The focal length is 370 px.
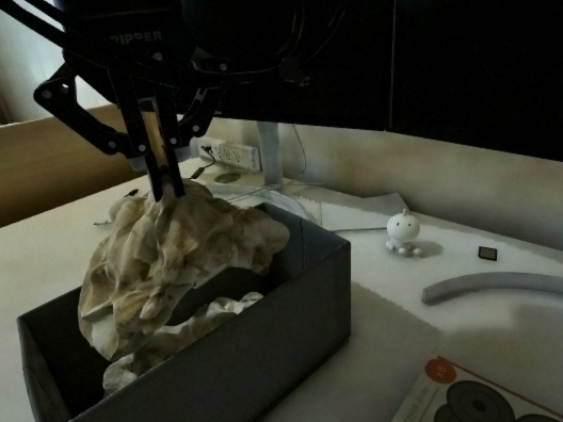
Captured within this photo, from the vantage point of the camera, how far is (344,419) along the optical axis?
1.135 ft

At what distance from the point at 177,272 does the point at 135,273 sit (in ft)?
0.11

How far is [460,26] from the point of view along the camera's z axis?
385mm

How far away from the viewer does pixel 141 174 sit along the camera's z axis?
42.31 inches

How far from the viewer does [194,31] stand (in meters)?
0.61

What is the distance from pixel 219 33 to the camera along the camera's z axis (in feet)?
1.93

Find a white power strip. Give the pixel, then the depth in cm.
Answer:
[231,156], 93.2 cm

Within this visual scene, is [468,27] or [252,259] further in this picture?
[468,27]

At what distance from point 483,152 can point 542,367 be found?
32.5 centimetres

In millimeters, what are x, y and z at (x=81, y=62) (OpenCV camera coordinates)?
(-124, -92, 226)

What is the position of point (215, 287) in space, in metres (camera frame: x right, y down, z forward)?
(-0.082, 0.095, 0.457)

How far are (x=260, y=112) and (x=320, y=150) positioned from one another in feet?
0.76

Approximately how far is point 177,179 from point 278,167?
0.53m

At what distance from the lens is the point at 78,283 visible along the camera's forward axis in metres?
0.57

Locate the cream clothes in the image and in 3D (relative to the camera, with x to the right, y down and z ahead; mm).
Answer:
[137, 280], at (-106, 51, 268)

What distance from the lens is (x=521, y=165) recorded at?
0.55 m

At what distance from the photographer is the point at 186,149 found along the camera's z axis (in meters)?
0.28

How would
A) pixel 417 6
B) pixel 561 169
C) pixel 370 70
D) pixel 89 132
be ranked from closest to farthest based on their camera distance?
pixel 89 132, pixel 417 6, pixel 370 70, pixel 561 169

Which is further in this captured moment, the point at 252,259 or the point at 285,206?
the point at 285,206
